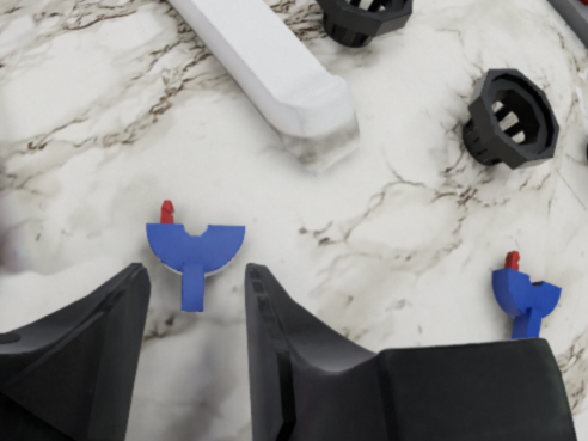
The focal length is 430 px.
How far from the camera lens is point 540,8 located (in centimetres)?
25.6

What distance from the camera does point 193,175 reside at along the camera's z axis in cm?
17.7

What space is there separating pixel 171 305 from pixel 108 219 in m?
0.045

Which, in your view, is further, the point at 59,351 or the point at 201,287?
the point at 201,287

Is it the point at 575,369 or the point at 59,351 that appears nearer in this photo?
the point at 59,351

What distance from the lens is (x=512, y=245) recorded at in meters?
0.200

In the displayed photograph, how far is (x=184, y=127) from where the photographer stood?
18.2 centimetres

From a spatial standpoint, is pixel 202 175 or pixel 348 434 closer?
pixel 348 434

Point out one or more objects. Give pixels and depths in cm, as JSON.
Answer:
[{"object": "net cup", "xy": [491, 149], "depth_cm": 18.0}, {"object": "blue half disc", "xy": [215, 240], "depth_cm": 15.8}]

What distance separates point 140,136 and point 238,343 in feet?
0.323

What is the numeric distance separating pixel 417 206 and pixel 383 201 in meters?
0.018

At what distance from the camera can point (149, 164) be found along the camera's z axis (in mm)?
175

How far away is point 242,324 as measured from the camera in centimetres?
16.6

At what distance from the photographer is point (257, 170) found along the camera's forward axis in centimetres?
18.3

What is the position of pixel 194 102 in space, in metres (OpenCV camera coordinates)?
(-0.044, -0.054, 0.186)

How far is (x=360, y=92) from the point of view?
203mm

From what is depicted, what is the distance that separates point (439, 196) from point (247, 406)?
0.419 ft

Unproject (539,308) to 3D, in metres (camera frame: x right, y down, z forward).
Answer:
(0.118, 0.039, 0.178)
